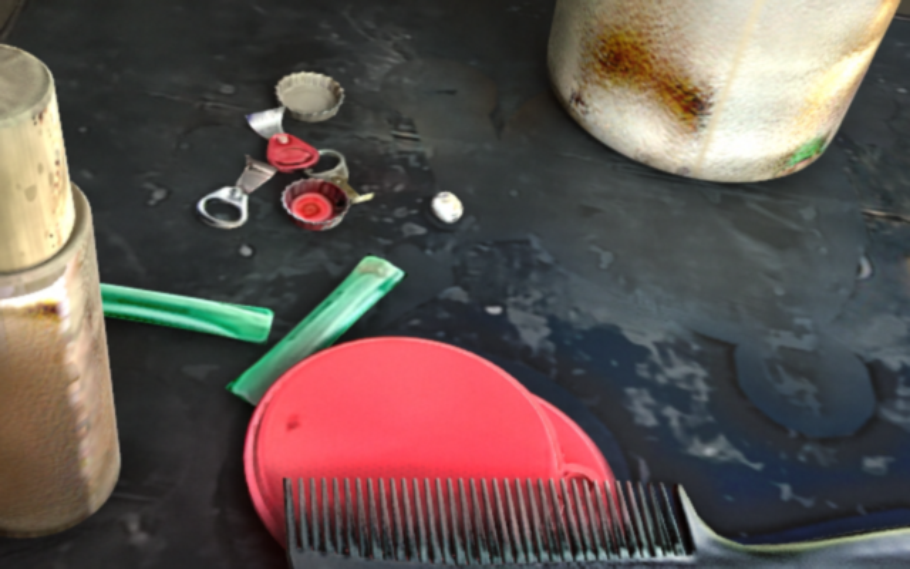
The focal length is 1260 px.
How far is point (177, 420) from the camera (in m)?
0.40
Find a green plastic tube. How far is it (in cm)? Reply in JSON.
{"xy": [322, 336], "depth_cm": 42.2}
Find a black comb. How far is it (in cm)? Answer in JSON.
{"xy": [835, 555], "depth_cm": 38.6}
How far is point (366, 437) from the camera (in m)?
0.38
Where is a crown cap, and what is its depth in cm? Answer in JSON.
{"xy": [313, 206], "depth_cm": 47.6}
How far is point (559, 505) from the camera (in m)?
0.38
